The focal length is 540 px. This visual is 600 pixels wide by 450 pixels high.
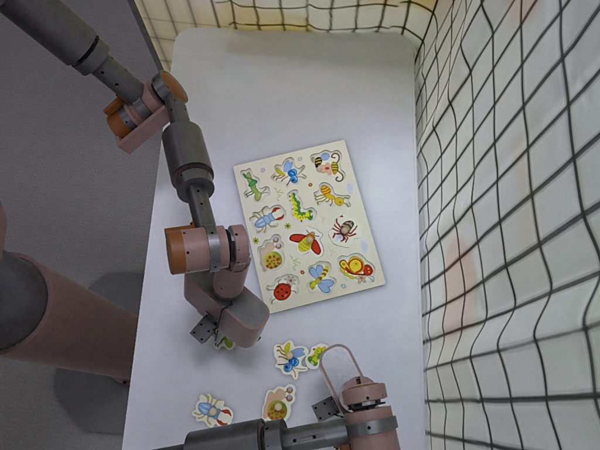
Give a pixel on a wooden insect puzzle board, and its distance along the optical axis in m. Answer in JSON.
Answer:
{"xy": [317, 176], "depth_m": 1.050}

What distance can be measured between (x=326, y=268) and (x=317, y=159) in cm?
21.9

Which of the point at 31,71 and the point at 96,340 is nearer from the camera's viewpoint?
the point at 96,340

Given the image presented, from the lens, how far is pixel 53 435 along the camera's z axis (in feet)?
5.273

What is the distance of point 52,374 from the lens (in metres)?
1.663

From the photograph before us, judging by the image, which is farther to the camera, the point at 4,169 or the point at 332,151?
the point at 4,169

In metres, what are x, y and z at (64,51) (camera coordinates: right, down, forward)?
(-0.329, -0.241, 0.756)

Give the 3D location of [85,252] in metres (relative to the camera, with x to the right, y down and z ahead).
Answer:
(-0.705, 0.092, 1.786)

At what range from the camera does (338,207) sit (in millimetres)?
1029

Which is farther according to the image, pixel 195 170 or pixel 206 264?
pixel 195 170

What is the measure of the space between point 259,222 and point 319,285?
164mm

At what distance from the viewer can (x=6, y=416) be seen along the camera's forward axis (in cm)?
162.6

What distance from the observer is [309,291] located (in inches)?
38.65

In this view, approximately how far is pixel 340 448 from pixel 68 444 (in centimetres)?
129.4

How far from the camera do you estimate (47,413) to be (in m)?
1.627

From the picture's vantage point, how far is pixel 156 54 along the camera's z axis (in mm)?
1320

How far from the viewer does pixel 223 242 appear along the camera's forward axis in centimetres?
65.8

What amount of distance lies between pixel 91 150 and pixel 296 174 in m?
1.128
